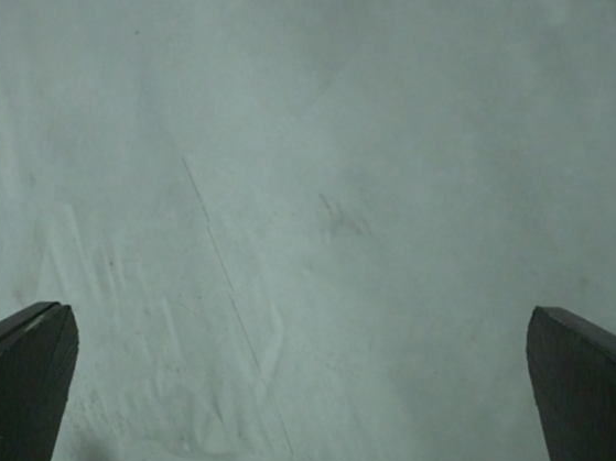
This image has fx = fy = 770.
(1) How far away does pixel 287,100 sit from the point where this was shot? I need it in centimetres.
Solution: 31.7
(2) Find which of pixel 39,58 and pixel 420,247 lies farther from the camera.
Solution: pixel 39,58
(3) Check whether the distance from the camera to pixel 515,111 exceeds 18 cm.
Solution: yes
(4) From the camera, how far is pixel 154,265? I need it in centimetres.
Solution: 38.3
(5) Work out how far pixel 39,58 is from pixel 420,247. I need it in centimetres.
Solution: 25.4
